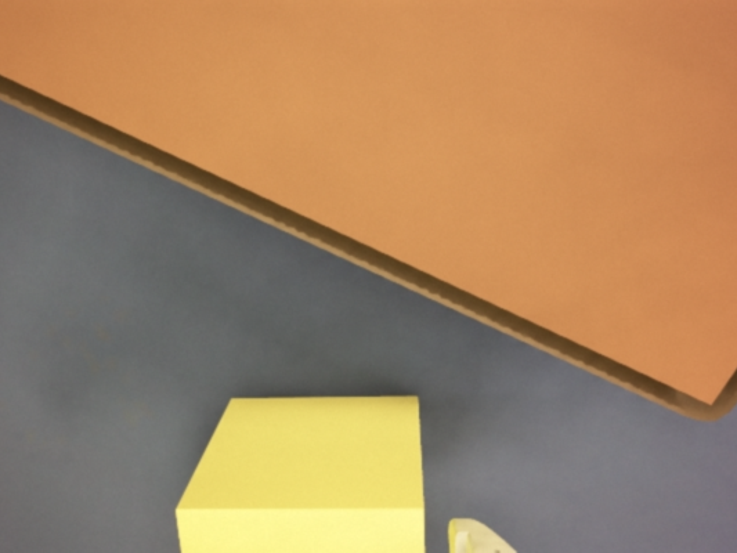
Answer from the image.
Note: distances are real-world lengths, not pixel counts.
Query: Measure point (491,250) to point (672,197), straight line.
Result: About 2.5 cm
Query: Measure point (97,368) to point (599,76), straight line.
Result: About 11.6 cm
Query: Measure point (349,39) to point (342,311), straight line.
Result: About 6.6 cm
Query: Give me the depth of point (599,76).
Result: About 9.3 cm
